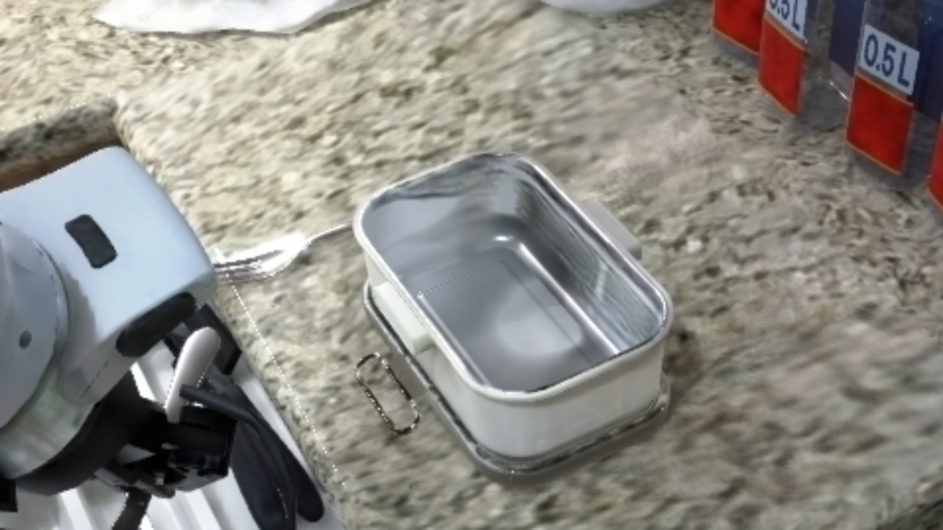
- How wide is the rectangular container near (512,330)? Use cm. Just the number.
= 13.5
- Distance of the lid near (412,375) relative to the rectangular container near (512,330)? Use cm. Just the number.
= 6.6
